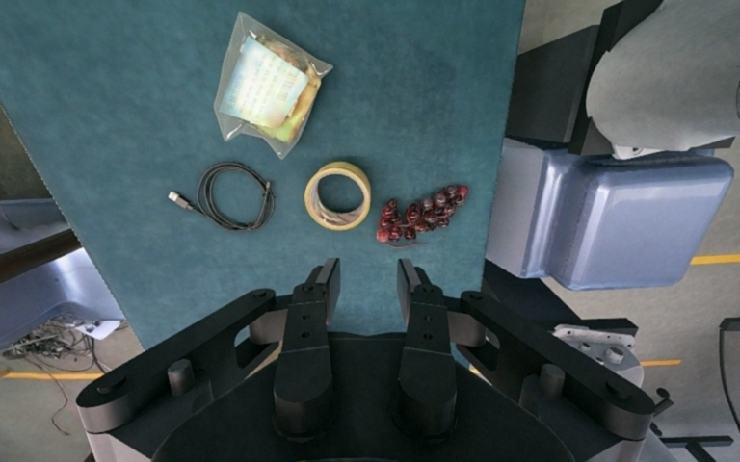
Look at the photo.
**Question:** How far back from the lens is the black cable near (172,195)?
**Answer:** 40.7 cm

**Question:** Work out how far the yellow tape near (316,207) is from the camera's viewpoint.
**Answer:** 38.5 cm

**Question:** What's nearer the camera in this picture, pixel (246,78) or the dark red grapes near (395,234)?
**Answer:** pixel (246,78)

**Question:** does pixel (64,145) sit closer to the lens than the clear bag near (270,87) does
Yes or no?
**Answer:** no

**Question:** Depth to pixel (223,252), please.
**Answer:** 45.7 cm

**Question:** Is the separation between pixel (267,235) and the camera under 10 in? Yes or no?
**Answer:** no

